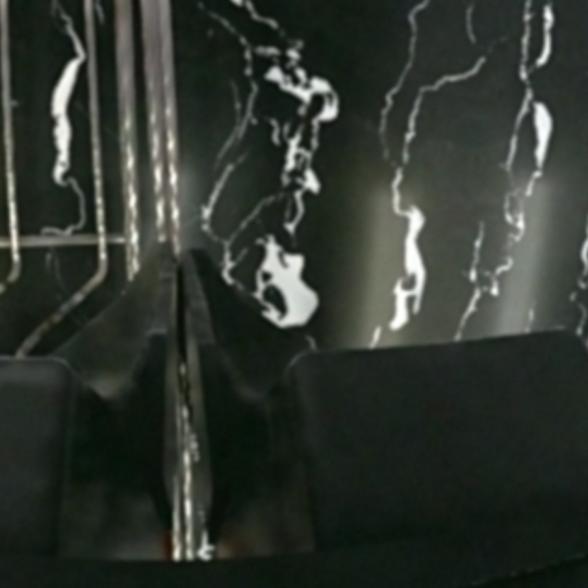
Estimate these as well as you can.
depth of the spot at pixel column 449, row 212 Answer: 0.259 m
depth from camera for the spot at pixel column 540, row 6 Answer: 0.240 m
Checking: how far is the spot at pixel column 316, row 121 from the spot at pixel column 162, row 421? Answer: 0.178 m
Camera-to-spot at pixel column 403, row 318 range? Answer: 0.269 m
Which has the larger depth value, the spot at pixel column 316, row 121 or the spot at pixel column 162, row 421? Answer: The spot at pixel column 316, row 121
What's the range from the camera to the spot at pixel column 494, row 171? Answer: 0.257 m
